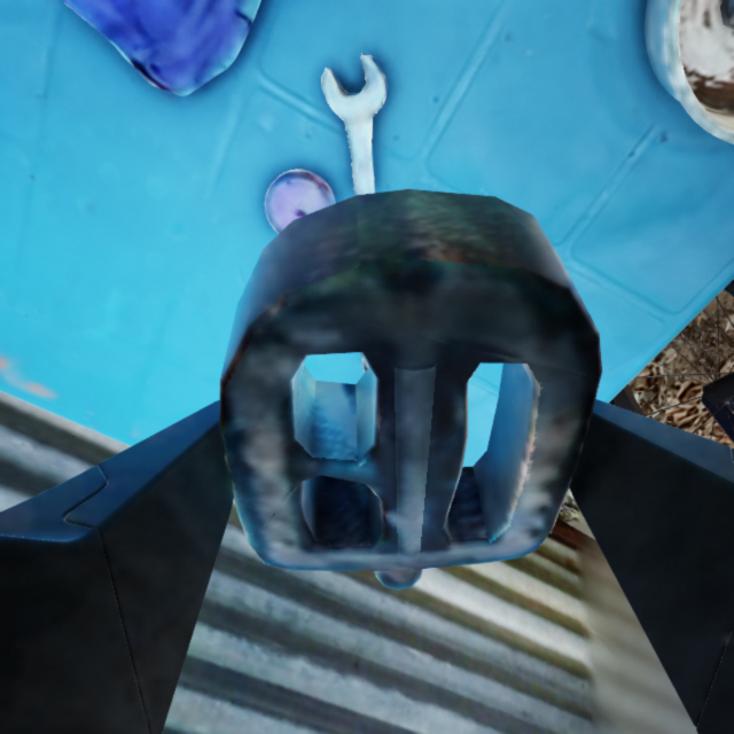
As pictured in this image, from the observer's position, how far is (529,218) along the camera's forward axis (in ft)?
0.261

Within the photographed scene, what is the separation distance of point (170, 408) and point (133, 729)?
338 mm

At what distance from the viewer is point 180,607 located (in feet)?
0.253

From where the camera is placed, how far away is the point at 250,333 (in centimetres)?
7.1

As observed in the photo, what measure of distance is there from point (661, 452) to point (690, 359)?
120.8cm

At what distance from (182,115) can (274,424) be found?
0.252 m

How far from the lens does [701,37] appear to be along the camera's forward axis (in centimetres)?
23.8

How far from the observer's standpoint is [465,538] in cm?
11.6

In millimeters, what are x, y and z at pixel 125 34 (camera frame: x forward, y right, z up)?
(244, -111, 153)

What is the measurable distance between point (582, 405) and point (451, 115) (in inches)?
8.92

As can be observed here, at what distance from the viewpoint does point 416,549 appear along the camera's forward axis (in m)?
0.115

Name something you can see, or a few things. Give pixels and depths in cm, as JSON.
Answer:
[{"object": "bicycle pedal", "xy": [295, 481], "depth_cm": 9.6}, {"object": "combination wrench", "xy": [359, 104], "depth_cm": 26.1}]

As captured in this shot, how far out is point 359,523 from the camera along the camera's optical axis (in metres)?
0.120

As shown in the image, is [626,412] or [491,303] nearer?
[491,303]

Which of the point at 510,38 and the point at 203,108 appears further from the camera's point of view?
the point at 203,108

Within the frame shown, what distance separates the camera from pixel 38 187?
0.996 ft

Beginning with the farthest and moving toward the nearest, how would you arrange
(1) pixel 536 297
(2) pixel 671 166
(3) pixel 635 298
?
(3) pixel 635 298
(2) pixel 671 166
(1) pixel 536 297

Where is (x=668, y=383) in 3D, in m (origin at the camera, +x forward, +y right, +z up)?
(1.138, 0.645, -0.036)
